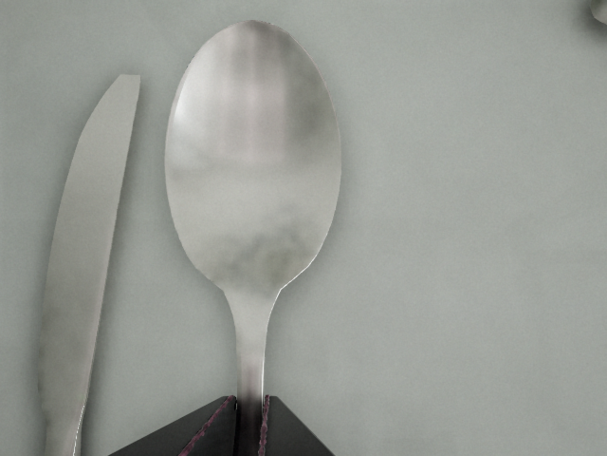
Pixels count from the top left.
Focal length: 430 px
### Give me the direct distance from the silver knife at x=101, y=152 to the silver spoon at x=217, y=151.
around 0.049m

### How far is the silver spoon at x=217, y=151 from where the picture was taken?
around 0.112m

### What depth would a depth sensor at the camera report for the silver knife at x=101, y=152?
around 0.137m

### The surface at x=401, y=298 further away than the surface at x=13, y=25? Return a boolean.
false

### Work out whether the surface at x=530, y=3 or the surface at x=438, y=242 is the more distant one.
the surface at x=530, y=3

